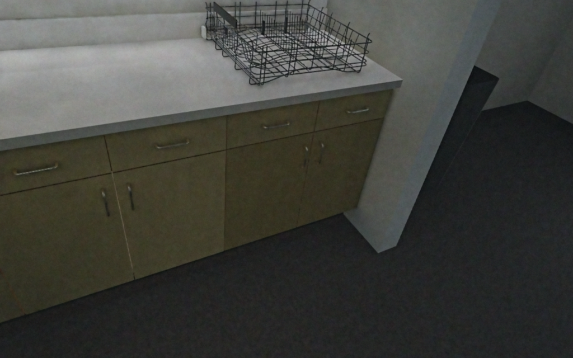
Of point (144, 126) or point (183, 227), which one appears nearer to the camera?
point (144, 126)

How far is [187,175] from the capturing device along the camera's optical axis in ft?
4.489

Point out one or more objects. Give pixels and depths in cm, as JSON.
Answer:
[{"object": "dish rack", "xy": [230, 18], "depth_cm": 138.1}, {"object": "door", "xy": [260, 183], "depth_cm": 157.8}]

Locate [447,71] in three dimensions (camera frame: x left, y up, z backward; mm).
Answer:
(-575, 382, -1380)

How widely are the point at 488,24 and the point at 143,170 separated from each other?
126.4cm

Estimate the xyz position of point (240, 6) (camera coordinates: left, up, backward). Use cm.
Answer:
(19.5, 73.9, -165.7)

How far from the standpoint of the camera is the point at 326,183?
5.878 feet

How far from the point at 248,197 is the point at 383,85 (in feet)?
2.310

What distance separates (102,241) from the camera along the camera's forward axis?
1.360m

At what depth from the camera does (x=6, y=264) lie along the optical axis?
123.1cm

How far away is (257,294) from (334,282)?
36.7 cm

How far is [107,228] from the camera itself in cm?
133.8

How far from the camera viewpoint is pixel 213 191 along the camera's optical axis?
147.5cm

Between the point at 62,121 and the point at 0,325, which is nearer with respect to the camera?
the point at 62,121

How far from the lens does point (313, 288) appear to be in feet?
5.798

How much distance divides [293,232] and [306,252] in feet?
0.478

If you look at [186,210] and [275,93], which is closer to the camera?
[275,93]

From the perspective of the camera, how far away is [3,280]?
126.1 cm
